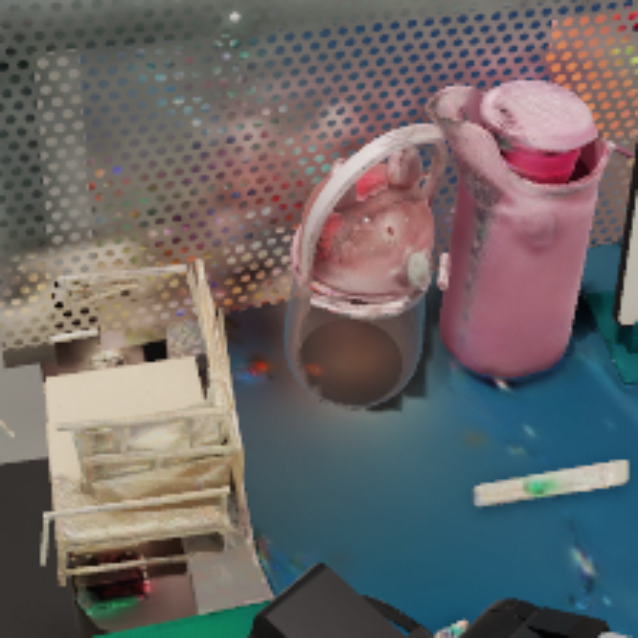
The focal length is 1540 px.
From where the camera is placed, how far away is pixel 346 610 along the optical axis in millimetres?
624

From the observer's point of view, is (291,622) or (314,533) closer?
(291,622)

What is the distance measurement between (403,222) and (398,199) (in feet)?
0.051

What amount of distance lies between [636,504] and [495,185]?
222 millimetres

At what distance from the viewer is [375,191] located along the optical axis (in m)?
0.932

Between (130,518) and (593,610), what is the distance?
0.278m

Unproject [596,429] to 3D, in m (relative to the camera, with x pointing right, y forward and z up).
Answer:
(0.181, 1.028, -0.072)

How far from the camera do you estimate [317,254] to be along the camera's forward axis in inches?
36.89

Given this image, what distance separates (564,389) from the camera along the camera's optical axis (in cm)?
105.0

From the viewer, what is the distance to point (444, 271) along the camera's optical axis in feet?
3.151

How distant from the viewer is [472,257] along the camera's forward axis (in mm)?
991

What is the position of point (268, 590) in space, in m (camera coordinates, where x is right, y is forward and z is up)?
(-0.030, 0.928, -0.161)

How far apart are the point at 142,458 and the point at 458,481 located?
0.210m

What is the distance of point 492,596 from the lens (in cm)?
93.4

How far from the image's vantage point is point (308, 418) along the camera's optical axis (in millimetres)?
1017

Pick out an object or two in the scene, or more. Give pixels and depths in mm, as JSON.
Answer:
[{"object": "wooden chair", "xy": [79, 400], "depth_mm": 981}, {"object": "pink bunny cup", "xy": [375, 260], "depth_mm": 923}, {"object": "little bench", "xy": [165, 441], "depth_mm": 905}, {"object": "pink water bottle", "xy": [510, 251], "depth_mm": 971}]

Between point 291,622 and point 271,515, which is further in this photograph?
point 271,515
